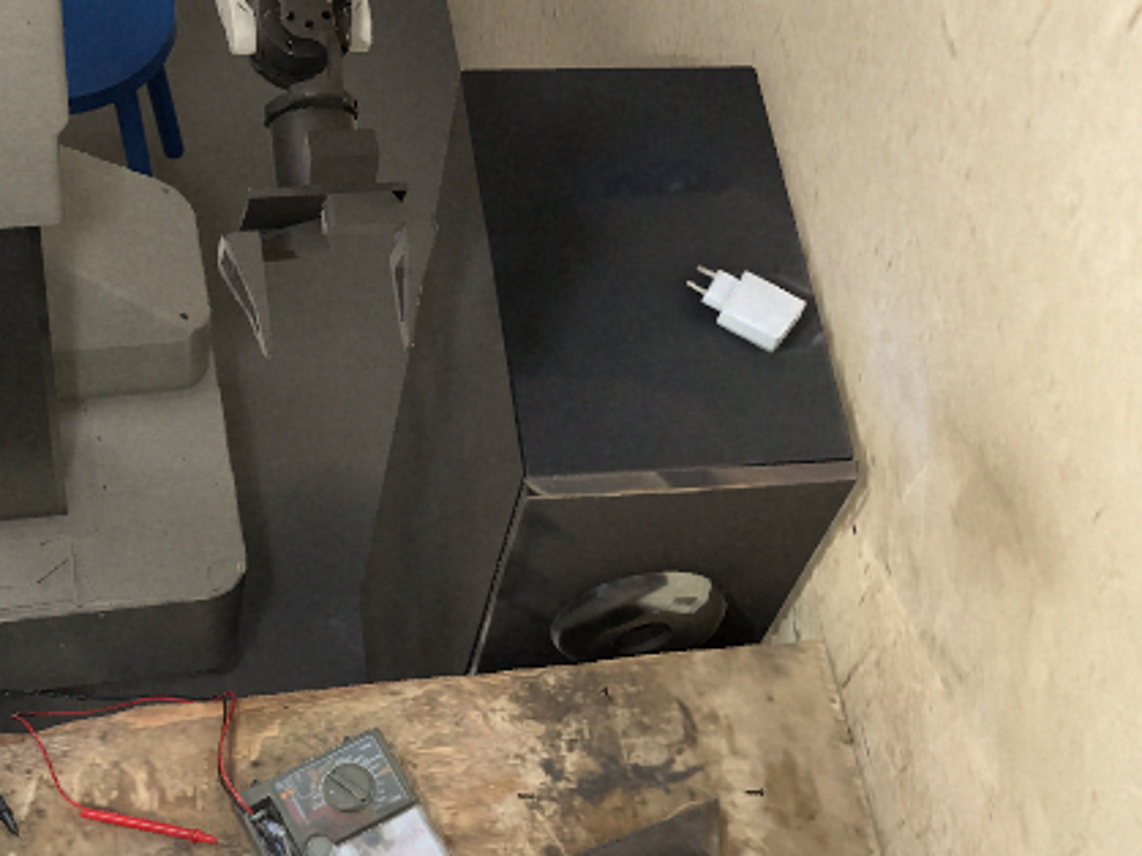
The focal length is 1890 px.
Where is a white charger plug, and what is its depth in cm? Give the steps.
Location: (737, 309)
Opposite edges: (727, 329), (756, 275)
Apparent size = √((756 - 727)² + (329 - 275)²) = 61 px
True size ≈ 5.1 cm
Distance from the camera = focal length · true size / apparent size = 1890 · 5.1 / 61 = 158.0 cm
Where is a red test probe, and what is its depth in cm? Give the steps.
Location: (140, 824)
Opposite edges: (79, 813), (223, 842)
Apparent size = √((223 - 79)² + (842 - 813)²) = 147 px
True size ≈ 10.9 cm
Distance from the camera = focal length · true size / apparent size = 1890 · 10.9 / 147 = 140.1 cm
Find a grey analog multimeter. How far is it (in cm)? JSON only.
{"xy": [325, 832], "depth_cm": 140.0}
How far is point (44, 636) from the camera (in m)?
2.086
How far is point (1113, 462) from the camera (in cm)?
111.0
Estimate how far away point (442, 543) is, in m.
1.783
